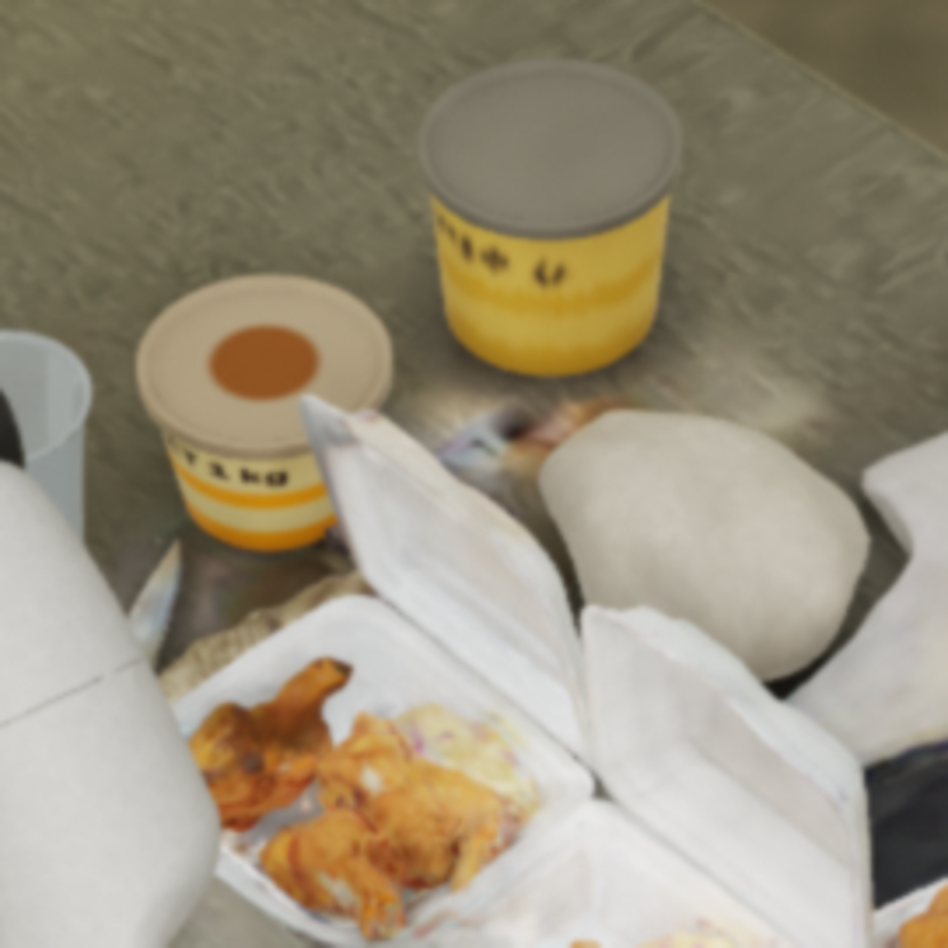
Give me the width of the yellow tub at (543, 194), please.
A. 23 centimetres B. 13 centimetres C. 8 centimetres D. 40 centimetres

B

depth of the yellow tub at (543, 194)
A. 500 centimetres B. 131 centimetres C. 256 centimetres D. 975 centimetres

C

